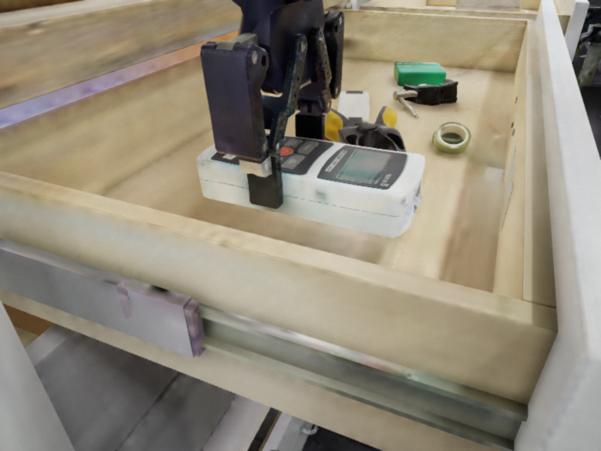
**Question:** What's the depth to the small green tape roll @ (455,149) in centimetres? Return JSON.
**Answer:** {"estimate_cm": 45.6}

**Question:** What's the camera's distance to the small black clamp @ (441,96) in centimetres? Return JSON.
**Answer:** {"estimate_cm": 59.5}

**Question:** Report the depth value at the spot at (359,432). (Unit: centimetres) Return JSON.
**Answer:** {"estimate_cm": 22.1}

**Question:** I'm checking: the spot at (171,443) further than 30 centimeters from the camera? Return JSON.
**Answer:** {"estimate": true}

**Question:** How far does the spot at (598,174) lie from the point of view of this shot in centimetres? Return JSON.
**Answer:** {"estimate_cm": 20.1}

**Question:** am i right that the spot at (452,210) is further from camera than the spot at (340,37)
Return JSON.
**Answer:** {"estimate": true}

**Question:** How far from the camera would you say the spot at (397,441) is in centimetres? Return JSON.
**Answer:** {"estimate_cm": 21.2}

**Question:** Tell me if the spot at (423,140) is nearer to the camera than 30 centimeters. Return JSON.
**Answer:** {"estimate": false}

